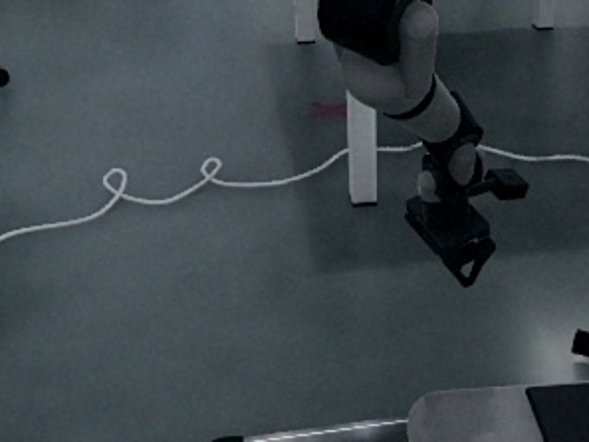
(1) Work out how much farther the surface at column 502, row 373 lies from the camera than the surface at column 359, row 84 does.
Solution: 0.63 m
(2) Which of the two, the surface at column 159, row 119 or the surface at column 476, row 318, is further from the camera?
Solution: the surface at column 159, row 119
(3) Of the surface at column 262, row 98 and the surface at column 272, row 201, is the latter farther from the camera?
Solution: nope
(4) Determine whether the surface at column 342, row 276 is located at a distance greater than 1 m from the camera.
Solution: yep
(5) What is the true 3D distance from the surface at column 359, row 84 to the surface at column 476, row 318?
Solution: 0.86 m
